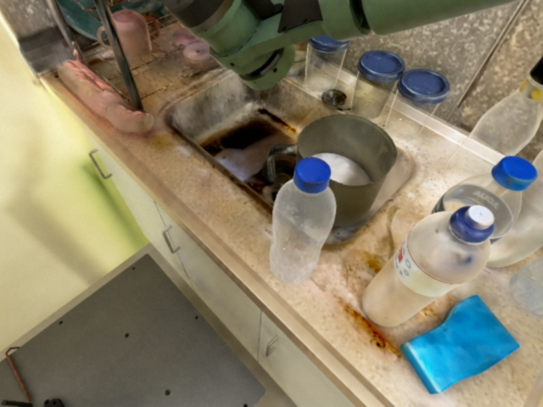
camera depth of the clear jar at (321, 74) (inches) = 26.4
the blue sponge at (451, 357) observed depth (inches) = 15.3
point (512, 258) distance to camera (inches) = 17.6
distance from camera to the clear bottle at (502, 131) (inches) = 17.6
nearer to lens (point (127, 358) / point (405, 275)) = point (405, 275)
